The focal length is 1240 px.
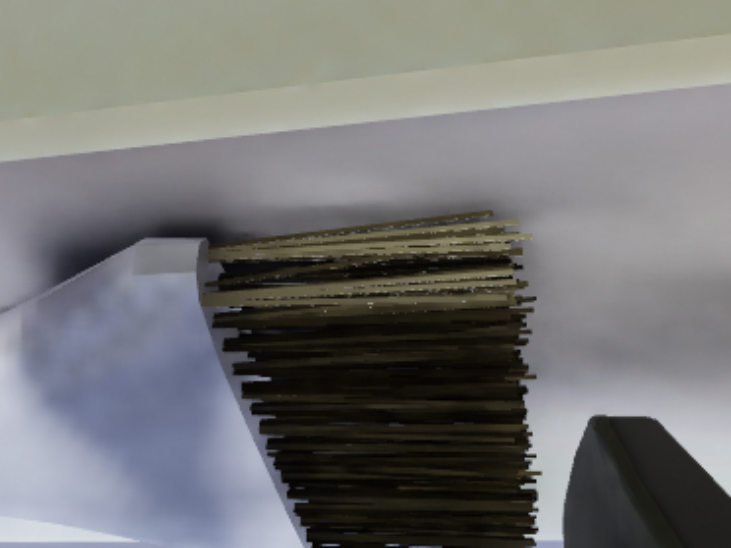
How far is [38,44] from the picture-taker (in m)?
0.059

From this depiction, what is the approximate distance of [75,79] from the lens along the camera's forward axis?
5.8cm

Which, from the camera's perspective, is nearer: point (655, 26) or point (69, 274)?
point (655, 26)

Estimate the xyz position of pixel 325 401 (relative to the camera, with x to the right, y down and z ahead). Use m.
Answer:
(-0.004, 0.013, 0.126)

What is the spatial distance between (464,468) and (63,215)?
51 mm

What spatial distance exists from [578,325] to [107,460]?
5.3 cm

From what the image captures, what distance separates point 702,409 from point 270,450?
4.9 centimetres

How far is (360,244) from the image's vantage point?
4.45 inches

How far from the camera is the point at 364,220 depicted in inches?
4.57

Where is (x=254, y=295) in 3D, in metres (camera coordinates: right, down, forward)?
(-0.010, 0.002, 0.112)

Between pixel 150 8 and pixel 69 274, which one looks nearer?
pixel 150 8

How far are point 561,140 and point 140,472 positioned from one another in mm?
64

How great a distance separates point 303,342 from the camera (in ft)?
0.392

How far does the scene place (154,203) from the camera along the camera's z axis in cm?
11.6

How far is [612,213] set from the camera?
0.370ft

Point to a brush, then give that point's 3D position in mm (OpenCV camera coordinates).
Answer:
(112,405), at (-26, 13, 127)

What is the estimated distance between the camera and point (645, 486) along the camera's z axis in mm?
84

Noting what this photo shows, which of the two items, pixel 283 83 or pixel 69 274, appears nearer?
pixel 283 83
